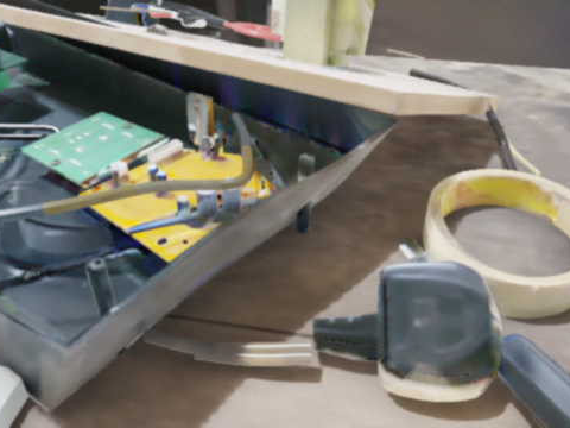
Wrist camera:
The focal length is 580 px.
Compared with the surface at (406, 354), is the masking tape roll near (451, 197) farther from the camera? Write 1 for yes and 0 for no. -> 1
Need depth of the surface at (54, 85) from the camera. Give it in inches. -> 17.2
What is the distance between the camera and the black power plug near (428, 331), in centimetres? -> 23.2
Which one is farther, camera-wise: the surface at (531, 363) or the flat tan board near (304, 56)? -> flat tan board near (304, 56)
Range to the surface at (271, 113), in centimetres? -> 33.7
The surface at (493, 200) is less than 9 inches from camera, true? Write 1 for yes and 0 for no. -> 0
